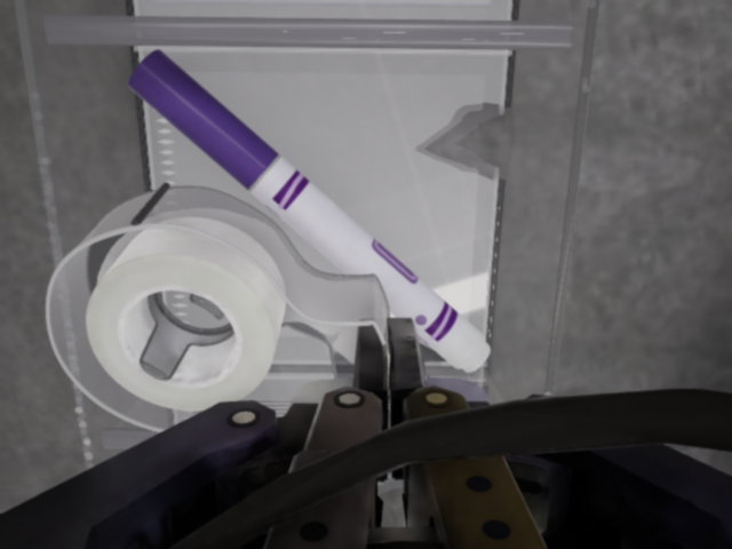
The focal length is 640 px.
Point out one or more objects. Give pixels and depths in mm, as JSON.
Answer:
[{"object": "white tape roll", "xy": [255, 271], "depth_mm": 146}]

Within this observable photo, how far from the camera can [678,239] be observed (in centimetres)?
21.6

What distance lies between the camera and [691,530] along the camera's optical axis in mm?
89

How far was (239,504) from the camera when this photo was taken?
75 mm

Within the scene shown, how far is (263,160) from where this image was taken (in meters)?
0.189

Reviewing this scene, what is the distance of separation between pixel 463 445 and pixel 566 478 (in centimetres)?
5.4

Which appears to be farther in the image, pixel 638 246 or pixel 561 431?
pixel 638 246

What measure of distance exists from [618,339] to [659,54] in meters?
0.096

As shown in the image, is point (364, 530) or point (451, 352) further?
point (451, 352)

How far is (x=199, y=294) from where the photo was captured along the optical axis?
140mm

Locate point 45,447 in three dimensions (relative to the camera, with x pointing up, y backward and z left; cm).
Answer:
(-6.6, -24.1, 12.1)

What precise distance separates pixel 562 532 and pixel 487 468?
35 millimetres

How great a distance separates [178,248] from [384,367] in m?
0.051

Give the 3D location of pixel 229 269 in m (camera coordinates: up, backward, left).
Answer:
(0.001, -0.138, 0.030)

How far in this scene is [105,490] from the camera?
92 mm

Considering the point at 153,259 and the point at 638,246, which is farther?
the point at 638,246

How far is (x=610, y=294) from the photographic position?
221mm

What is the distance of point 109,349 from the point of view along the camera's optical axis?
147mm
